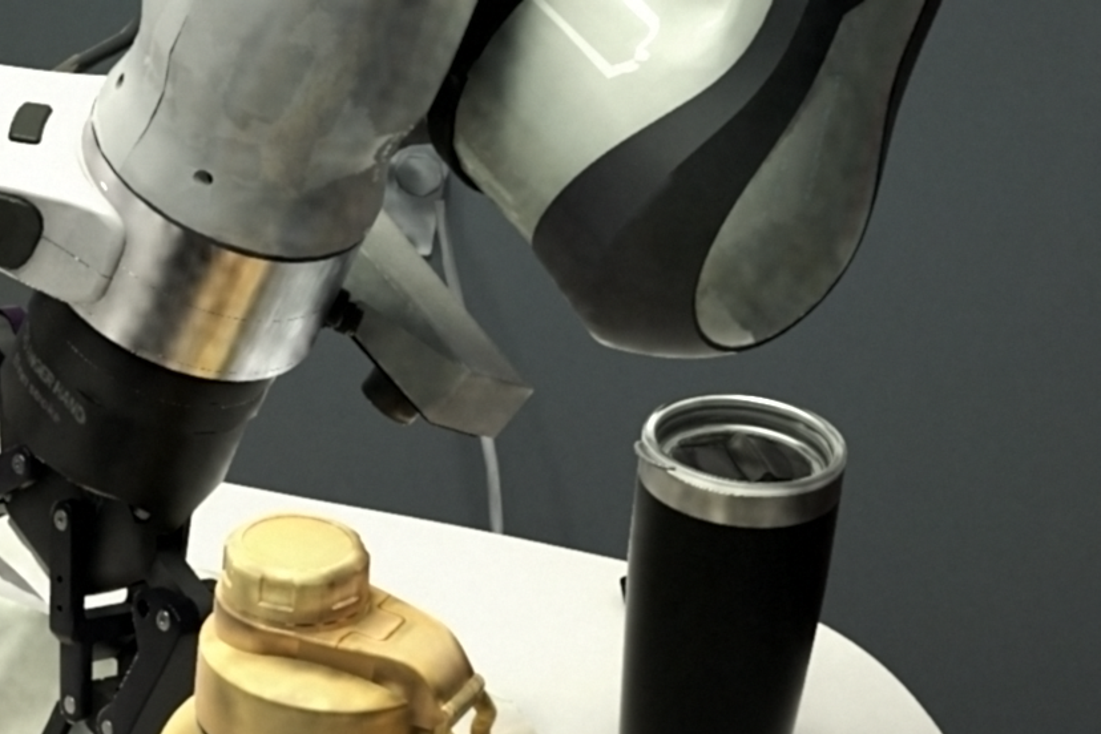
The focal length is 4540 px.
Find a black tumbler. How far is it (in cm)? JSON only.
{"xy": [714, 685], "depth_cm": 158.3}
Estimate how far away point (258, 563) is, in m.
1.220
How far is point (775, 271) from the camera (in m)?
1.253
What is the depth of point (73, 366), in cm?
130.7
